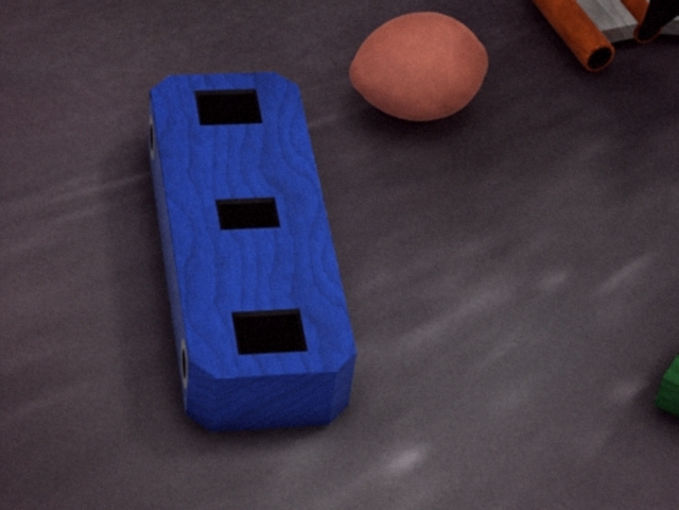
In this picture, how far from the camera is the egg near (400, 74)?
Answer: 0.789 metres
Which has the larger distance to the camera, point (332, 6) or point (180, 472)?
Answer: Point (332, 6)
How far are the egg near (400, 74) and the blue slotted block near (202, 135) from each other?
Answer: 0.083 metres
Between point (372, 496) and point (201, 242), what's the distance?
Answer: 0.108 metres
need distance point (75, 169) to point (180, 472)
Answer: 0.148 metres
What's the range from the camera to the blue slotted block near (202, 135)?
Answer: 0.758 metres
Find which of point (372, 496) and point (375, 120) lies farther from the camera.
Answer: Point (375, 120)
